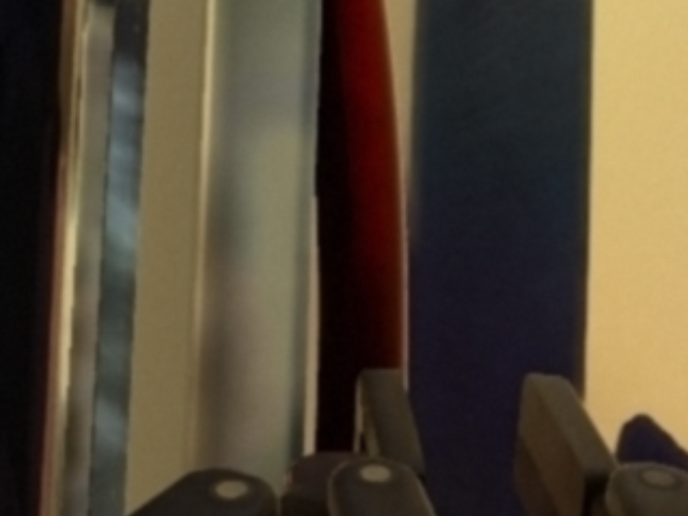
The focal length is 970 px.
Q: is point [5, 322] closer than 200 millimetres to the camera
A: No
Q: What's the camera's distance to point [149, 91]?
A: Roughly 20.5 centimetres
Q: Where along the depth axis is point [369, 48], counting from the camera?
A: Roughly 19.0 centimetres
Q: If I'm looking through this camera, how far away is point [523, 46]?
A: Roughly 21.9 centimetres
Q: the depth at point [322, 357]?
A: Roughly 19.5 centimetres
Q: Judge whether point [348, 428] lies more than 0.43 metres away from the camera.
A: No
